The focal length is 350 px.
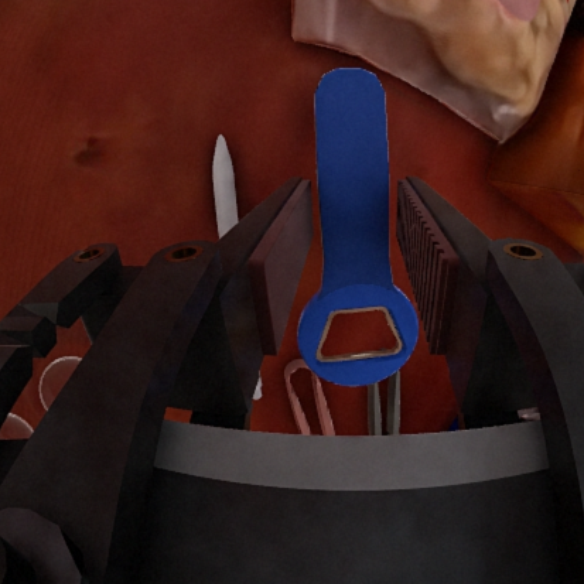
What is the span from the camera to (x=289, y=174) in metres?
0.168

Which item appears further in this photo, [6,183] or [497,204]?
[497,204]

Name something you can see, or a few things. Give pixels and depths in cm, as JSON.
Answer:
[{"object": "pink thread snips", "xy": [317, 392], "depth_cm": 20.4}, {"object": "blue bottle opener", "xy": [355, 266], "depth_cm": 12.5}]

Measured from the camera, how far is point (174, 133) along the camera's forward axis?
0.149 meters

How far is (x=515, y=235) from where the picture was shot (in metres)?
0.217

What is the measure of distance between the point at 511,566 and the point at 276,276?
6.1 cm

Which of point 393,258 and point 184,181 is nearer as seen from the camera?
point 184,181

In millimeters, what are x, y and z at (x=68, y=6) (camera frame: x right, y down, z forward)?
(-120, -133, 110)

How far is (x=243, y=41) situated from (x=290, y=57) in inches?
0.98

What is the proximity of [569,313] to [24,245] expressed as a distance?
20.7cm

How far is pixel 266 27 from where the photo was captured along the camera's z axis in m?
0.138

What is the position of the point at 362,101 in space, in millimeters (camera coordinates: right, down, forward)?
(22, -63, 103)

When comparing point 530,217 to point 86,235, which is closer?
point 86,235

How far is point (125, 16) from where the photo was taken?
0.121 metres

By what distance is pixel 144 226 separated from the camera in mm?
161

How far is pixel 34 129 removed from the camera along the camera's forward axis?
13.0 centimetres

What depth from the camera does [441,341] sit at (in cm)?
6.3

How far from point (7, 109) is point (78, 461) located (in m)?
0.193
